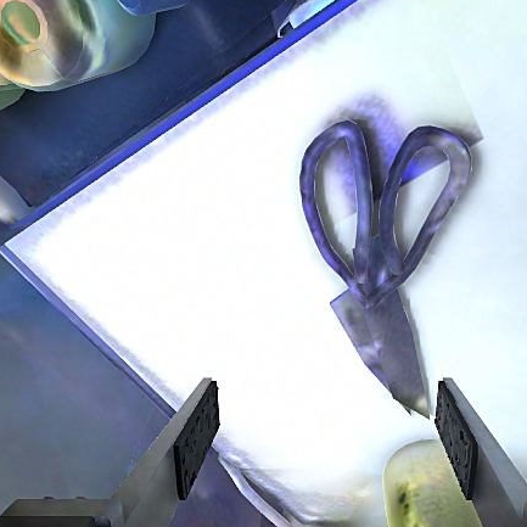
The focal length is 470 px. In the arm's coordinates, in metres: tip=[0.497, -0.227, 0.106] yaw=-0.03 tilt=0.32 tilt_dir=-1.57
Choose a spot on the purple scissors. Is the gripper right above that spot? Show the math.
Purple scissors: pixel (390, 348)
Spot straight below the gripper: (327, 288)
Error right in the image: about 0.040 m
Error up in the image: about -0.043 m
Image right, in the arm's axes = (cos(yaw), sin(yaw)) = (cos(-0.03), sin(-0.03)) = (1.000, -0.030)
Image up, in the arm's axes = (-sin(yaw), cos(yaw)) = (0.030, 1.000)
Move = error right * image right + error up * image up = 0.040 * (1.000, -0.030) + (-0.043) * (0.030, 1.000) = (0.039, -0.044) m
New position = tip + move = (0.497, -0.227) + (0.039, -0.044) = (0.536, -0.271) m
Length of the move = sqrt(0.039^2 + (-0.044)^2) = 0.059 m
Lined up (within 0.02 m)? 0.059 >= 0.02, so no
